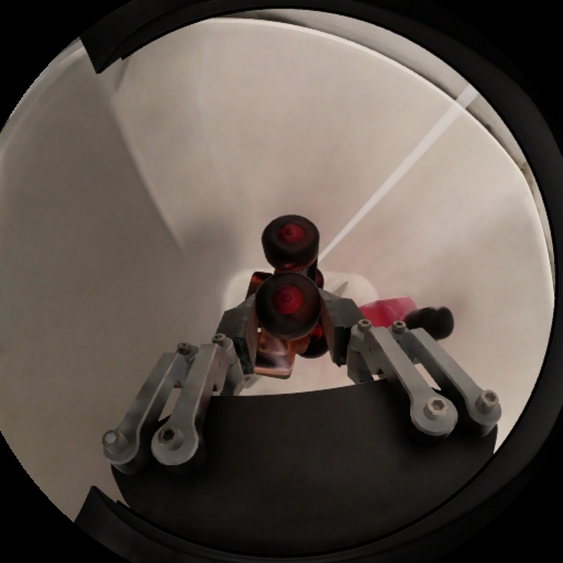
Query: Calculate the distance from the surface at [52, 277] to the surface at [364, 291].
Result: 0.35 m
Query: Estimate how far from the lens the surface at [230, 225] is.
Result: 0.19 m
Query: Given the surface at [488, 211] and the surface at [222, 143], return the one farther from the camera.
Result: the surface at [488, 211]
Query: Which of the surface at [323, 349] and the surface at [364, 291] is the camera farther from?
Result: the surface at [364, 291]
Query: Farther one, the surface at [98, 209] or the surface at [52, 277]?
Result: the surface at [98, 209]
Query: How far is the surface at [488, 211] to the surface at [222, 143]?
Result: 0.28 m
